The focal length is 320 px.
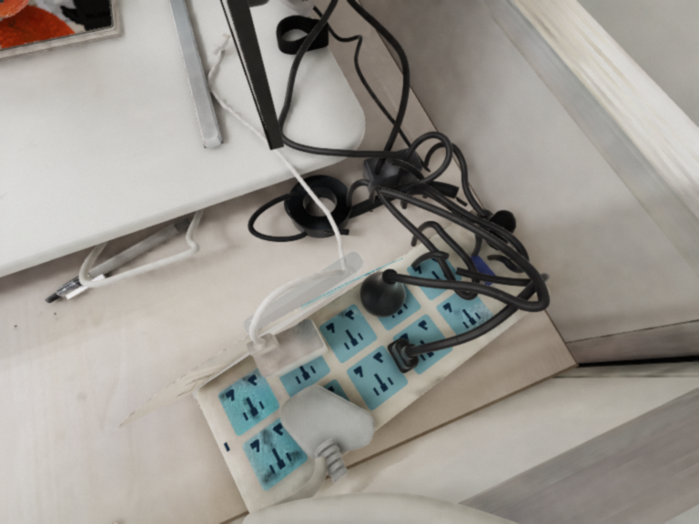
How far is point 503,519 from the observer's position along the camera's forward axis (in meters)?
0.062

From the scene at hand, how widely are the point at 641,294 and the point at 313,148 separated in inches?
10.06

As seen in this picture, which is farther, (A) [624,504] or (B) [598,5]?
(B) [598,5]

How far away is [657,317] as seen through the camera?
197mm

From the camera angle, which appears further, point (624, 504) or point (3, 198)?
point (3, 198)

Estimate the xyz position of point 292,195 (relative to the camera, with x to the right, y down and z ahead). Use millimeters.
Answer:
(-55, -64, 304)

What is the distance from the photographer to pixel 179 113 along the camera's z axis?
29.3 centimetres

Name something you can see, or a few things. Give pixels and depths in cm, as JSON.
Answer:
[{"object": "grey plug", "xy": [315, 409], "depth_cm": 20.9}, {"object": "charger", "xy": [286, 354], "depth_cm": 20.4}]

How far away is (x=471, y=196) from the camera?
0.907 ft

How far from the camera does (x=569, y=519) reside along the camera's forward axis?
4.26 inches

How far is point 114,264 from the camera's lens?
0.295m

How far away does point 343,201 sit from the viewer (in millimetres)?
307

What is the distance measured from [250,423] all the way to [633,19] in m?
0.337

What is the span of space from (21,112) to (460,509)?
44.1cm

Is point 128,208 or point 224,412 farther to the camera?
point 128,208

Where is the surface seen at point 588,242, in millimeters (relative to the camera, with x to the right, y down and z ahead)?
(170, -14, 225)

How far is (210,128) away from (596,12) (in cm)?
28.0

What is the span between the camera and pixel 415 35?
34.2cm
